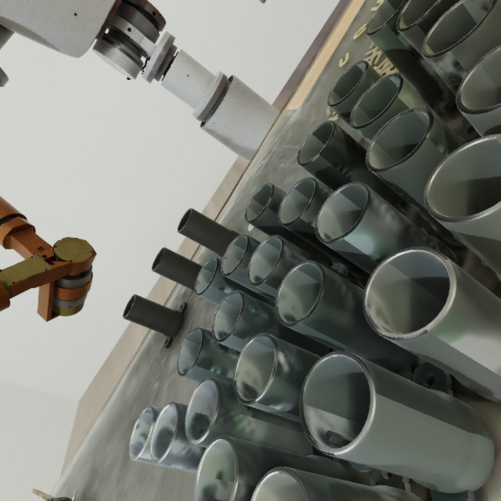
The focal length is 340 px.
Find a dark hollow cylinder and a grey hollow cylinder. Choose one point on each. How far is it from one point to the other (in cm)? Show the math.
Dark hollow cylinder: at (155, 315), depth ≈ 27.7 cm
Grey hollow cylinder: at (439, 302), depth ≈ 8.9 cm
Gap in the image plane ≈ 13.3 cm
Depth gap = 27.7 − 8.9 = 18.8 cm
Distance = √(gap in the image plane² + depth gap²) = √(13.3² + 18.8²) = 23.0 cm
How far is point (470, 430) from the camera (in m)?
0.08
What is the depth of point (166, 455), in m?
0.12
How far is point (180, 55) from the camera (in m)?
0.82
